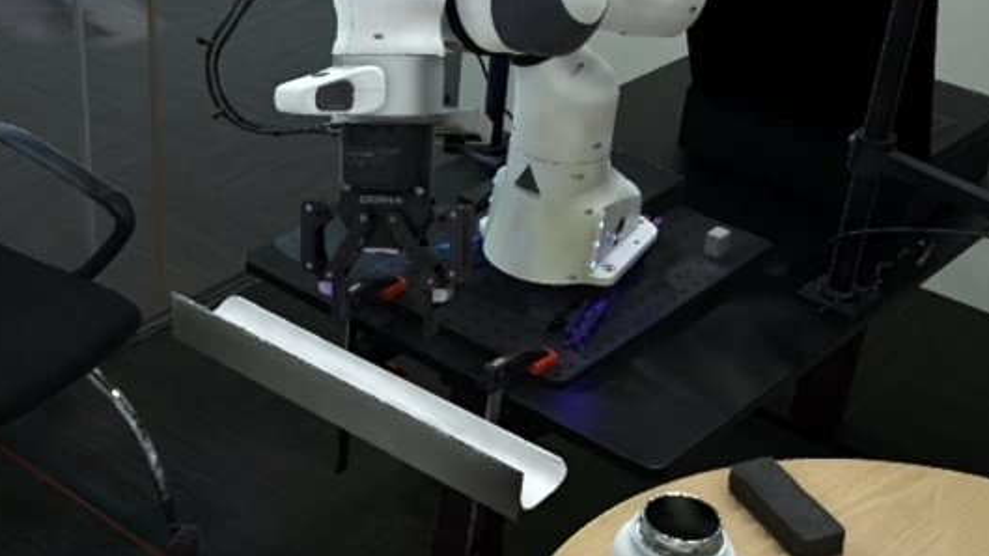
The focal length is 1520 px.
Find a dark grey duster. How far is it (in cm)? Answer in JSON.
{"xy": [820, 536], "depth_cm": 140.7}
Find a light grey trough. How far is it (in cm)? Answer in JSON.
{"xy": [254, 353], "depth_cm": 104.3}
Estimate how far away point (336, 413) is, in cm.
100.9
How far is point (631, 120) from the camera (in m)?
2.238
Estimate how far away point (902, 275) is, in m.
1.873
